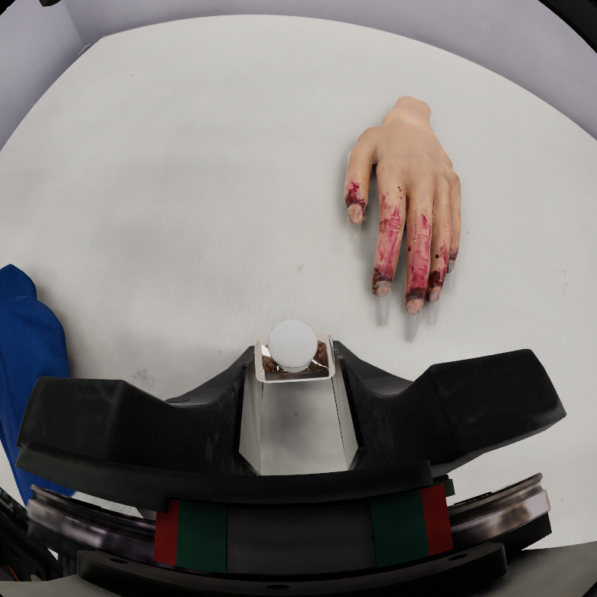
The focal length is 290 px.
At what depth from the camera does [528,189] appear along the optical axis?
0.229m

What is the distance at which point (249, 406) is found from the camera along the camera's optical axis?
0.105 m

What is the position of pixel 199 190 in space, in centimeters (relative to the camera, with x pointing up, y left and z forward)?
(8.4, 7.8, 20.8)

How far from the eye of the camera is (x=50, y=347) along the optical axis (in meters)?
0.138

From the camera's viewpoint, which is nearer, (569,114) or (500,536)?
(500,536)

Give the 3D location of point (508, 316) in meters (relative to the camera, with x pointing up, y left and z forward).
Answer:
(-0.014, -0.168, 0.190)

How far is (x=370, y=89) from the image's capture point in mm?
252

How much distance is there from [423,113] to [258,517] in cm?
29.3

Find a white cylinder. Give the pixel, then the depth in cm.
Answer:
[302,343], 8.8 cm

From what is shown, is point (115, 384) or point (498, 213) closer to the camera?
point (115, 384)

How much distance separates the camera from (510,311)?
19.1 centimetres

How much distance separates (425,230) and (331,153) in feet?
0.357

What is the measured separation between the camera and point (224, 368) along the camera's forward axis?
174mm

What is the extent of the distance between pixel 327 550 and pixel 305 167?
0.771ft

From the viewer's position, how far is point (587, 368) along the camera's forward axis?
0.179 metres

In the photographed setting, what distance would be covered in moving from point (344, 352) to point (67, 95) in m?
0.511

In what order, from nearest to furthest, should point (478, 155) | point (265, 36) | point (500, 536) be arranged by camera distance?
point (500, 536) < point (478, 155) < point (265, 36)

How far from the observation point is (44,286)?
183 mm
